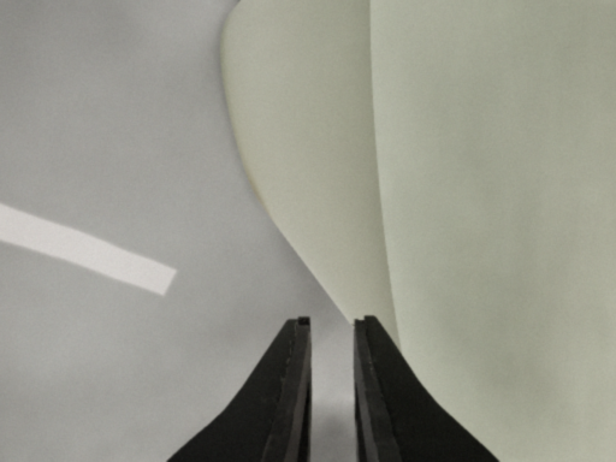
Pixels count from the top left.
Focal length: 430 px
| point [561, 37] depth value | 67 mm |
| point [39, 113] camera range | 380 mm |
| estimated 3D distance, point [98, 42] to point [39, 113] | 81 mm |
| point [150, 5] camera range | 384 mm |
| depth to point [98, 42] | 379 mm |
